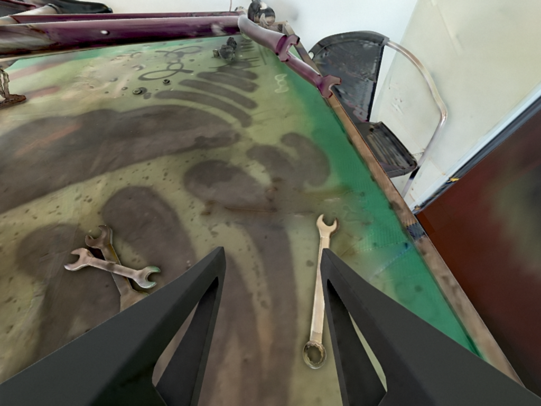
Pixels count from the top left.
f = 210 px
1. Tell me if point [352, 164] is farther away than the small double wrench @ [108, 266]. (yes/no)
Yes
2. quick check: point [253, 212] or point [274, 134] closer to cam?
Point [253, 212]
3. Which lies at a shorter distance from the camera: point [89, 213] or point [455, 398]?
Point [455, 398]
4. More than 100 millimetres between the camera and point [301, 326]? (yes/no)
Yes
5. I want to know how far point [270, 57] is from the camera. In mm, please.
587 millimetres
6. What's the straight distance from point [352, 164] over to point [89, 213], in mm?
448 millimetres
